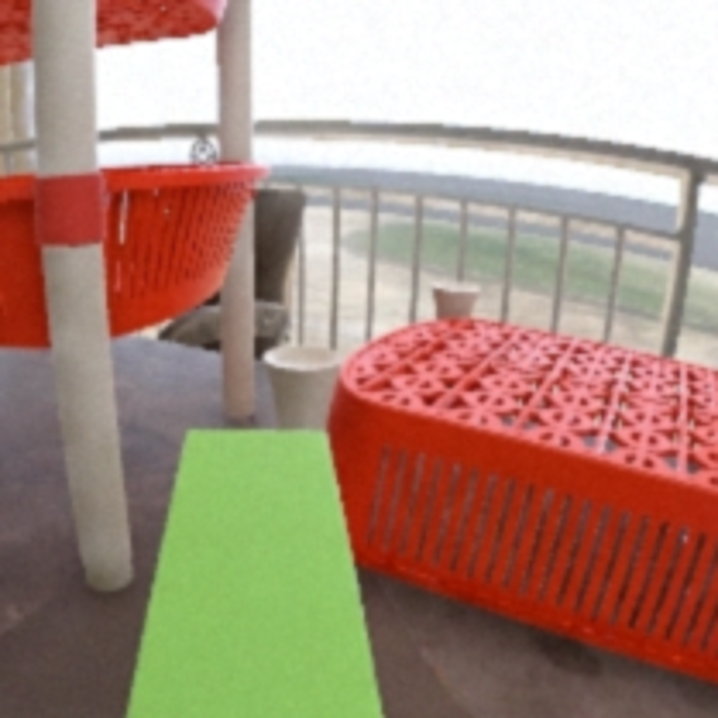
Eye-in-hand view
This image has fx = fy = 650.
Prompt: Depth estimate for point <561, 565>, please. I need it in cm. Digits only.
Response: 22.6

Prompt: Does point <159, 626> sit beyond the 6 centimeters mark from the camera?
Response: Yes

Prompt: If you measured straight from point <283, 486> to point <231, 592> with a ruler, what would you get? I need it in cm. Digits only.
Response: 3.9

